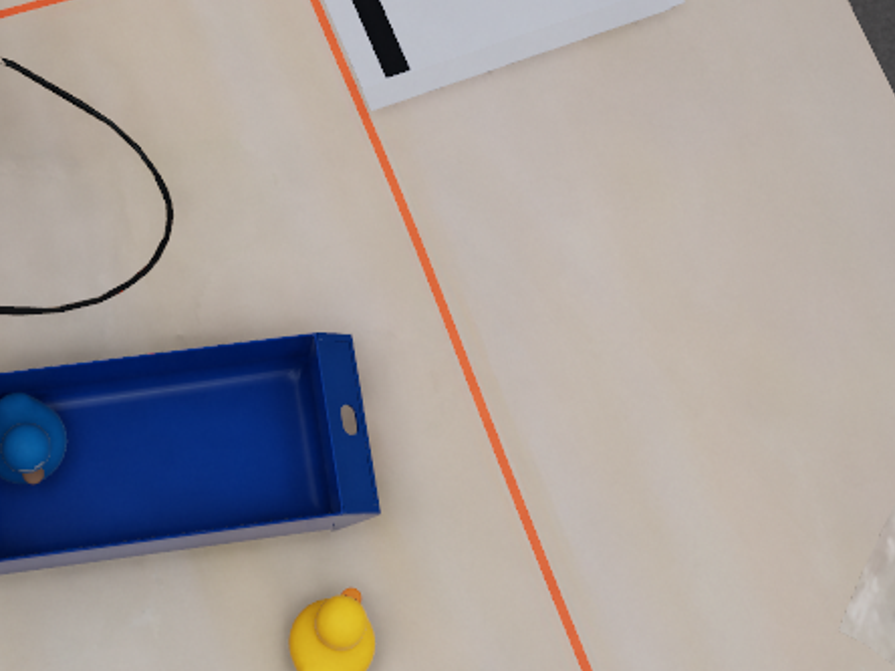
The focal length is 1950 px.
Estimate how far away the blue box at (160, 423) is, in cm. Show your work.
True size: about 10.5 cm
Edges: (151, 353), (177, 549)
Apparent size = sqrt((177 - 151)^2 + (549 - 353)^2) = 198 px
Depth = focal length * true size / apparent size = 1950 * 10.5 / 198 = 103.4 cm
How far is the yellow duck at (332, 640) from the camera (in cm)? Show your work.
True size: about 4.6 cm
Edges: (290, 656), (372, 627)
Apparent size = sqrt((372 - 290)^2 + (656 - 627)^2) = 87 px
Depth = focal length * true size / apparent size = 1950 * 4.6 / 87 = 103.1 cm
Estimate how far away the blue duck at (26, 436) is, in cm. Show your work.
True size: about 4.5 cm
Edges: (5, 479), (43, 403)
Apparent size = sqrt((43 - 5)^2 + (479 - 403)^2) = 85 px
Depth = focal length * true size / apparent size = 1950 * 4.5 / 85 = 103.2 cm
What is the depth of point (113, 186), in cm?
114.4
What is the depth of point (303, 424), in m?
1.090
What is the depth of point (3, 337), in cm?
110.4
